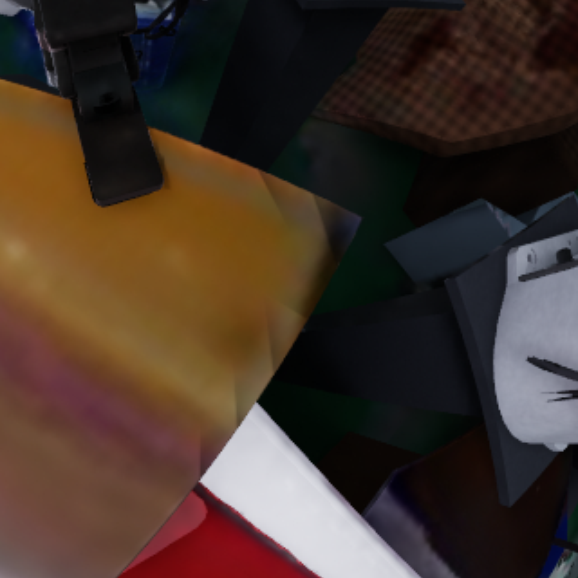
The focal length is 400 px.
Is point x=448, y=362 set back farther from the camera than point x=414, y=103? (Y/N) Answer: N
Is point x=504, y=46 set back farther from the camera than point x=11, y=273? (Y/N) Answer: Y
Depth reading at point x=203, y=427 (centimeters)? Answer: About 11.4 centimeters.
